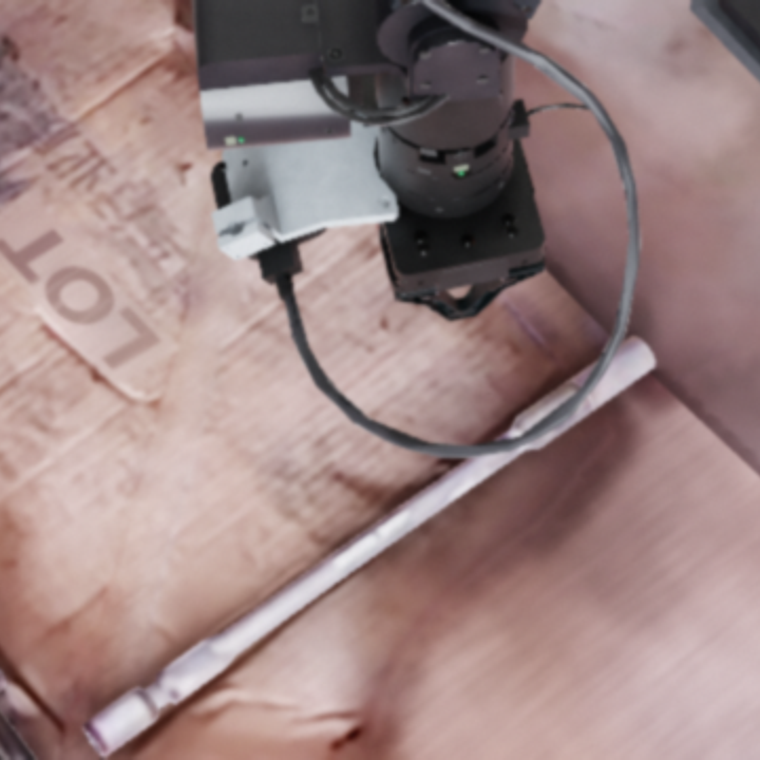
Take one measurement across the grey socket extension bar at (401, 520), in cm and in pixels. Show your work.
True span ≈ 31.7 cm
Edges: (90, 742), (647, 347)
Span in the image = √((647 − 90)² + (742 − 347)²) = 683 px
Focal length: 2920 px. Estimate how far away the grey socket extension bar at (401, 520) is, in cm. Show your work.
Depth = focal length × true span ÷ span in the image = 2920 × 31.7 ÷ 683 = 135.5 cm
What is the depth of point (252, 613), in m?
1.311
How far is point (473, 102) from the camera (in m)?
1.158
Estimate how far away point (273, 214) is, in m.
1.233
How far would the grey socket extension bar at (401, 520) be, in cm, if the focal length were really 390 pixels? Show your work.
Depth = focal length × true span ÷ span in the image = 390 × 31.7 ÷ 683 = 18.1 cm
